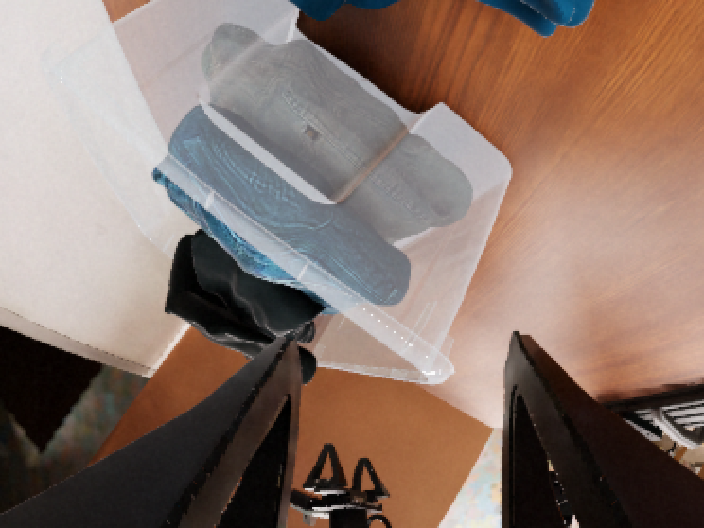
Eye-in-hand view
Does the gap between the lens and the clear plastic container at 339,212 exceed 100 mm? Yes.
Where along the depth axis is the surface at 674,122, counting from the camera? Reply in plain English. The distance between the lens and the surface at 674,122 is 147 mm.
From the camera's point of view, is the surface at 229,264 or the surface at 566,82 farther away? Reply in plain English. Depth comparison of the surface at 566,82 and the surface at 229,264: the farther is the surface at 229,264.
Is the surface at 299,16 in excess of 100 mm from the lens? Yes.
How much more depth does the surface at 496,326 have than the surface at 256,462? Reply in plain English. Relative to the camera, the surface at 496,326 is deeper than the surface at 256,462 by 370 mm.
how far between the surface at 229,264 and the clear plastic container at 339,212
Reply in plain English. In the real scene, the surface at 229,264 and the clear plastic container at 339,212 are separated by 163 mm, point to point.
Estimate the distance between the camera and the surface at 27,209. Reply in plain English. Measured from the camera, the surface at 27,209 is 425 mm away.
Can you measure the surface at 674,122 to the surface at 27,209? Reply in plain English. The actual distance between the surface at 674,122 and the surface at 27,209 is close to 630 mm.
